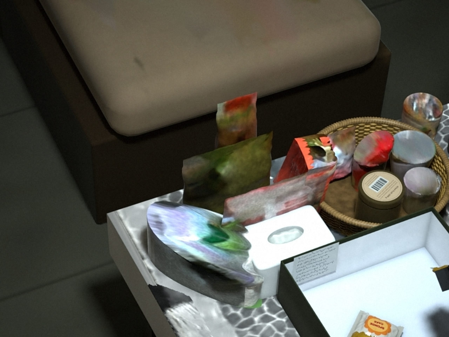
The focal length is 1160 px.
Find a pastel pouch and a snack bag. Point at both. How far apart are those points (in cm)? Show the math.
Pastel pouch: at (202, 265), depth ≈ 218.3 cm
Snack bag: at (255, 210), depth ≈ 221.0 cm
Offset across the image ≈ 14.5 cm
Depth offset = 221.0 - 218.3 = 2.7 cm
Straight-line distance = sqrt(offset across the image^2 + depth offset^2) = sqrt(14.5^2 + 2.7^2) = 14.7 cm
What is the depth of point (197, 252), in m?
2.182
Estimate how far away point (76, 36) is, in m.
2.776
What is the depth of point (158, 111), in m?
2.663
